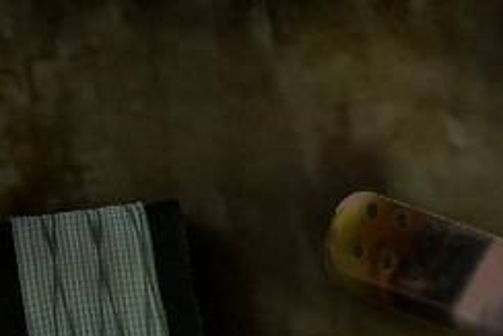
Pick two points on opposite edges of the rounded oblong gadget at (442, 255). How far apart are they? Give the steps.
Physical span ≈ 4.4 cm
Endpoints: (420, 319), (455, 222)
Span in pixels = √((455 - 420)² + (319 - 222)²) = 103 px
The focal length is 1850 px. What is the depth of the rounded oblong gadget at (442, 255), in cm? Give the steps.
Depth = focal length × physical span / span in pixels = 1850 × 4.4 / 103 = 79.0 cm
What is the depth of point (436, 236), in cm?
77.4
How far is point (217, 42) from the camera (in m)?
0.852
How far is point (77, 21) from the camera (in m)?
0.862
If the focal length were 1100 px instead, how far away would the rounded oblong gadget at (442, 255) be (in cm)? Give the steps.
Depth = focal length × physical span / span in pixels = 1100 × 4.4 / 103 = 47.0 cm
